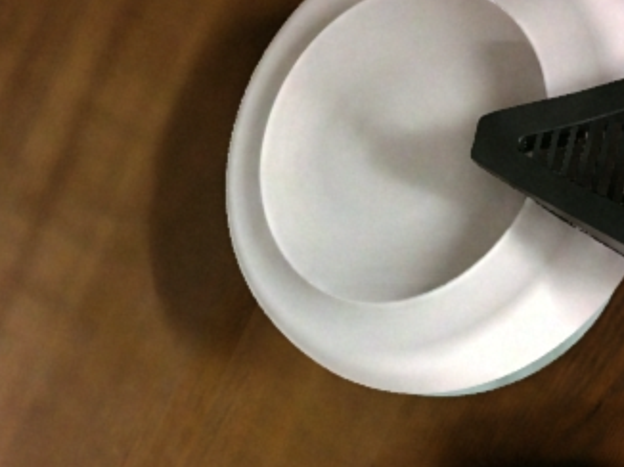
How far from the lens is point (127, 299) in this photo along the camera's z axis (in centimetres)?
37.7

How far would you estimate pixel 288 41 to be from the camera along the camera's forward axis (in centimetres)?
30.2

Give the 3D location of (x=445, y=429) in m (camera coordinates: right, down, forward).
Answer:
(0.067, 0.099, 0.347)

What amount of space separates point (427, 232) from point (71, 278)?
0.222 m

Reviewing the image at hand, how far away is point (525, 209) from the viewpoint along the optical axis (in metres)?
0.225

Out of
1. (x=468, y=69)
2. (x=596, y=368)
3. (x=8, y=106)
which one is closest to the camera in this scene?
(x=468, y=69)

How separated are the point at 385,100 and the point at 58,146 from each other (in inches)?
8.25

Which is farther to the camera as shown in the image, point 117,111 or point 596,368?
point 117,111

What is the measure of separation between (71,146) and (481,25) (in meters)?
0.240

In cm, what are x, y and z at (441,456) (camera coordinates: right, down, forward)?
(6.5, 11.2, 34.6)

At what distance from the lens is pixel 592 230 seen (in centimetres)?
20.7

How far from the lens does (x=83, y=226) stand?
38.4 centimetres

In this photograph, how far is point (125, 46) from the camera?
39.0 centimetres

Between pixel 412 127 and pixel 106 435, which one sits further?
pixel 106 435

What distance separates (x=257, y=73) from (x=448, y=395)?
0.579 feet

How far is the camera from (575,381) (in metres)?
0.341

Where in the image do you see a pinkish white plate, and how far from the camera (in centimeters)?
[312, 136], 28.5 centimeters

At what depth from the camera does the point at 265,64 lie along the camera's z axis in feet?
1.010
